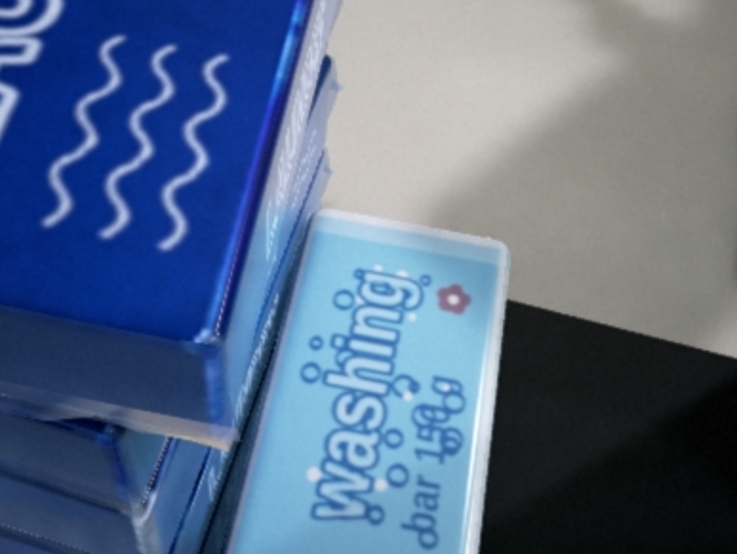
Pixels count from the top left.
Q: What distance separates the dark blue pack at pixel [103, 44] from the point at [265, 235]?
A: About 3.5 cm.
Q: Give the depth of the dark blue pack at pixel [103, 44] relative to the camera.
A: About 13.8 cm.
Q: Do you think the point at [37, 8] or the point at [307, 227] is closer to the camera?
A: The point at [37, 8].
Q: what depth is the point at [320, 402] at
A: About 21.7 cm.
